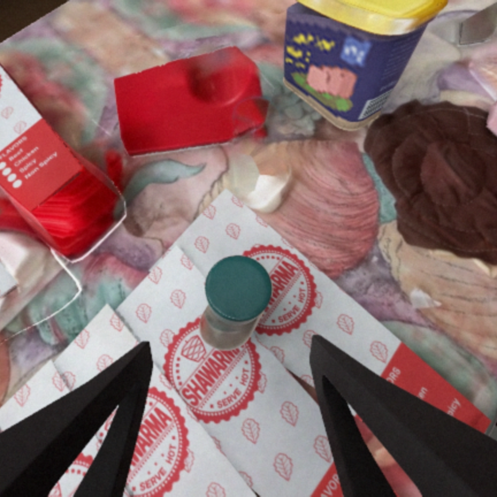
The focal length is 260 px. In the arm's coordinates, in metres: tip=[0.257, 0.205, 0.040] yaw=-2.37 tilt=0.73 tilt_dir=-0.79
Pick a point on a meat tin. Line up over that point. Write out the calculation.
Meat tin: pixel (342, 65)
Where the gripper would land: (231, 347)
Offset right in the picture ≈ 0.101 m
Offset up in the picture ≈ 0.237 m
Picture right, in the arm's axes = (cos(yaw), sin(yaw)) = (cos(-2.37), sin(-2.37)) = (-0.717, -0.697)
Picture up, in the arm's axes = (-sin(yaw), cos(yaw)) = (0.697, -0.717)
Move = offset right × picture right + offset up × picture up = 0.101 × (-0.717, -0.697) + 0.237 × (0.697, -0.717) = (0.093, -0.240) m
Target = tip + move = (0.257, 0.205) + (0.093, -0.240) = (0.350, -0.035) m
Length of the move = √(0.093² + (-0.240)²) = 0.257 m
Already lined up (within 0.02 m)? 0.257 ≥ 0.02, so no
